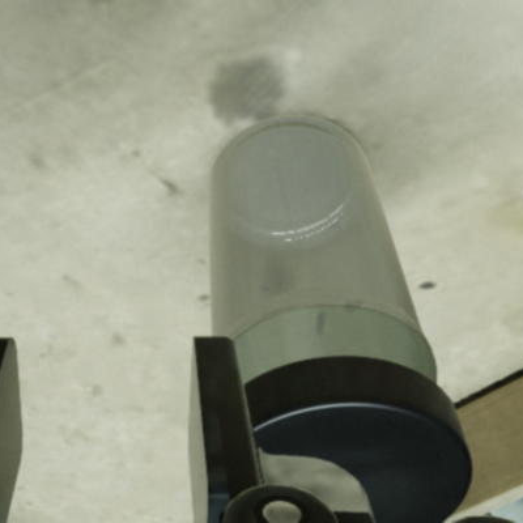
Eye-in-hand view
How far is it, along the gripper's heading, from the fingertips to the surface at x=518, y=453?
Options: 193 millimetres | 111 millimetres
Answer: 111 millimetres
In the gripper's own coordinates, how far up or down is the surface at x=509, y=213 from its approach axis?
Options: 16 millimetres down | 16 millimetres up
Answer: 16 millimetres down
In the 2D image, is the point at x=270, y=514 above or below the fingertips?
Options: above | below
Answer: below
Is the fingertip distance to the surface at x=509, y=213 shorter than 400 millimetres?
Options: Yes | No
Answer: Yes
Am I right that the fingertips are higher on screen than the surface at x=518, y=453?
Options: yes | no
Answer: yes
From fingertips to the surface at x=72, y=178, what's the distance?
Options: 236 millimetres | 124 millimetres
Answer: 124 millimetres
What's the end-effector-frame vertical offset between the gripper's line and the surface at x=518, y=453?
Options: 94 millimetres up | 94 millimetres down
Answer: 94 millimetres down
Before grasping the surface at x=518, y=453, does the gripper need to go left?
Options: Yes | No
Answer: No
